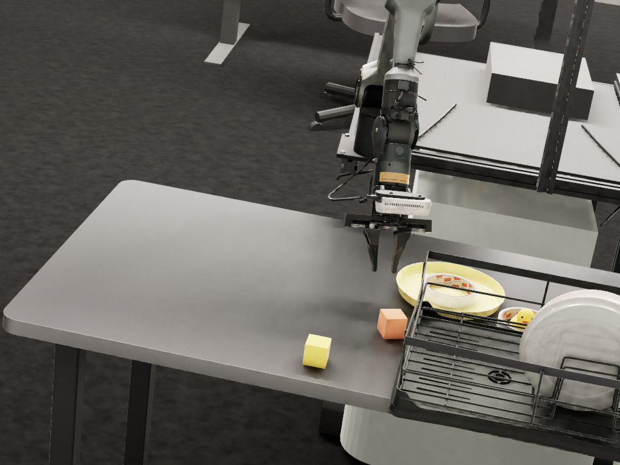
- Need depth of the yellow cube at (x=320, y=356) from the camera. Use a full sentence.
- Along the camera's viewing axis, the yellow cube at (x=320, y=356) is 1.95 meters out.
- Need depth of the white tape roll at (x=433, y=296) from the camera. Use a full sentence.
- Along the camera's viewing axis, the white tape roll at (x=433, y=296) is 2.18 meters out.
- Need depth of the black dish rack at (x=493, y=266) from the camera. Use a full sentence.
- Along the camera's viewing axis, the black dish rack at (x=493, y=266) is 2.06 meters out.
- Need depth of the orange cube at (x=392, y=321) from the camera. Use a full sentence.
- Along the camera's viewing axis, the orange cube at (x=392, y=321) is 2.05 meters out.
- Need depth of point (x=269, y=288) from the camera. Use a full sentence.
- Along the camera's viewing axis, point (x=269, y=288) is 2.17 meters out.
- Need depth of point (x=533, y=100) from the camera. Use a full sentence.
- Along the camera's viewing axis, point (x=533, y=100) is 2.93 meters out.
